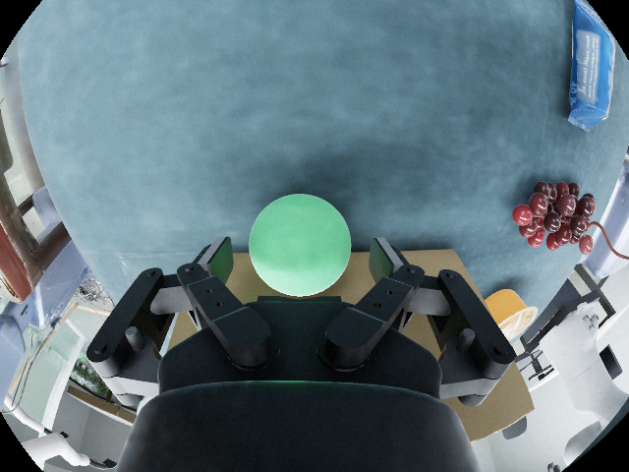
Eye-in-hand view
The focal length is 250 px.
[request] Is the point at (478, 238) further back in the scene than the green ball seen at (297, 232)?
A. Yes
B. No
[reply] A.
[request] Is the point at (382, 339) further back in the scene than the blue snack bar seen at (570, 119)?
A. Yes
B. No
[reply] B.
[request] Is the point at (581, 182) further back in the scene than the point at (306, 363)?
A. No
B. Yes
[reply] B.
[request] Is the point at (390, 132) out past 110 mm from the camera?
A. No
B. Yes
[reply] B.
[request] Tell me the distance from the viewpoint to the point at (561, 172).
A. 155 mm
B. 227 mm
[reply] A.
